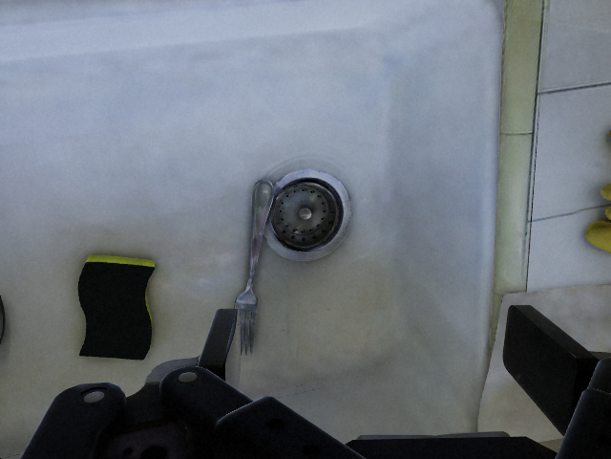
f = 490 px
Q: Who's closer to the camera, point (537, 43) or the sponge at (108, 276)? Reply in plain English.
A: Pretty sure it's point (537, 43).
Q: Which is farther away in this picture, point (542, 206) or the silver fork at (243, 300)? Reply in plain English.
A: That's the silver fork at (243, 300).
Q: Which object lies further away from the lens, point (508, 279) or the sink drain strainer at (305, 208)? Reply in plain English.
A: The sink drain strainer at (305, 208) lies farther out.
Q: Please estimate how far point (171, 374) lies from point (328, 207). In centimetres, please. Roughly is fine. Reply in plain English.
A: Just about 50 centimetres.
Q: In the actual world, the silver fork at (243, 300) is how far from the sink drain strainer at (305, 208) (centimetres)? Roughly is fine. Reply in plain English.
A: 13 centimetres
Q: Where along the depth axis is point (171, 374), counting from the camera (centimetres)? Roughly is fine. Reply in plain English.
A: Its depth is about 11 centimetres.
